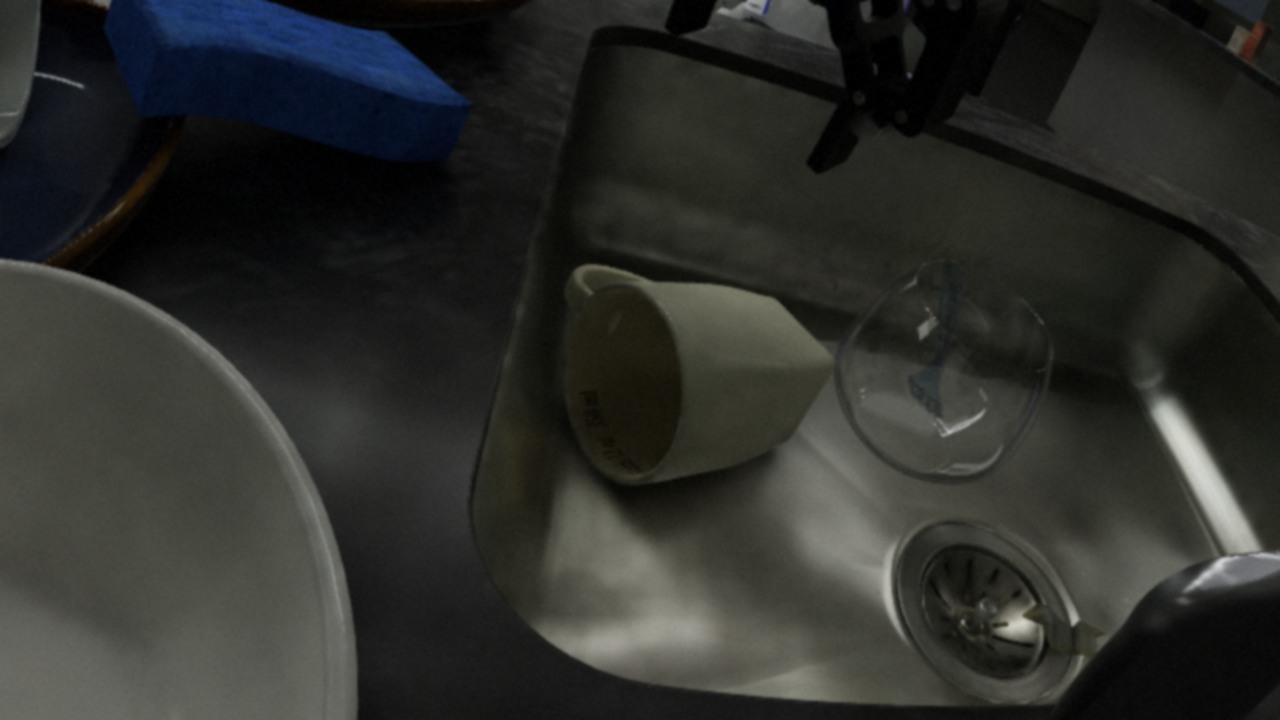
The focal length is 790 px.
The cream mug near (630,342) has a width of 4.9in.
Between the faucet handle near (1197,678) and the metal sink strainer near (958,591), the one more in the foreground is the faucet handle.
